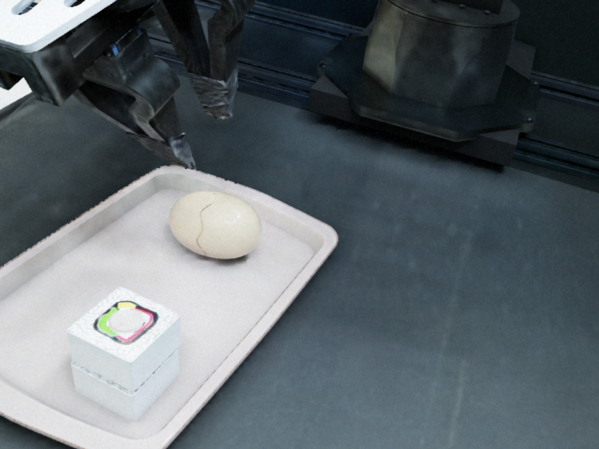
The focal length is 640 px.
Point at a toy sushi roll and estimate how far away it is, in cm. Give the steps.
Position in the image: (123, 336)
Opposite edges: (82, 316), (167, 358)
Span in the image = √((167 - 82)² + (358 - 316)²) = 95 px
Physical span ≈ 4.4 cm
Depth = focal length × physical span / span in the image = 640 × 4.4 / 95 = 29.6 cm
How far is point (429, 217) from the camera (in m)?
0.491
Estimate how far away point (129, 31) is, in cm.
24.9
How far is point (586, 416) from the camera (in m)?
0.359
